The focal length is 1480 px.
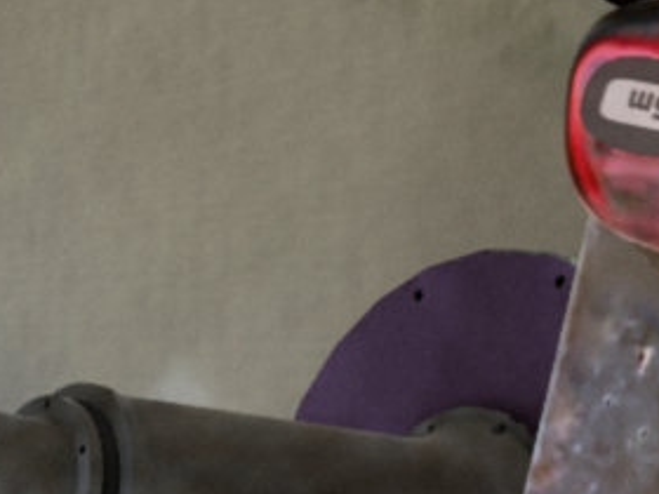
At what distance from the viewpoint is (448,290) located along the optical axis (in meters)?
1.433

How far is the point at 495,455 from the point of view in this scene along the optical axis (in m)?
1.295

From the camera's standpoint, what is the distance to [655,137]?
404 millimetres

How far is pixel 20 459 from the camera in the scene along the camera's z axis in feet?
3.291

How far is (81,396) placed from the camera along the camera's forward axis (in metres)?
1.088

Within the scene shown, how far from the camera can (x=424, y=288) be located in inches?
57.40

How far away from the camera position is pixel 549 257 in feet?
4.419

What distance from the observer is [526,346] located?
1.342 m

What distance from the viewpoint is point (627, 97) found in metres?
0.415
